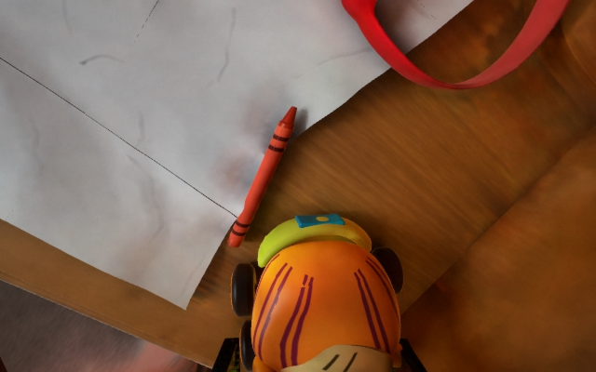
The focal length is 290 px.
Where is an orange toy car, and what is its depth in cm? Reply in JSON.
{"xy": [328, 323], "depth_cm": 12.5}
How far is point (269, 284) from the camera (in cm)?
13.3
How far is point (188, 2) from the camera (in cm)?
11.9
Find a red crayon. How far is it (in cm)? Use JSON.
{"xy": [283, 136], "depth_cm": 14.2}
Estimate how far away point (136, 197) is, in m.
0.15
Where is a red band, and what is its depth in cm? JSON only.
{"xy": [361, 8], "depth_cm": 11.2}
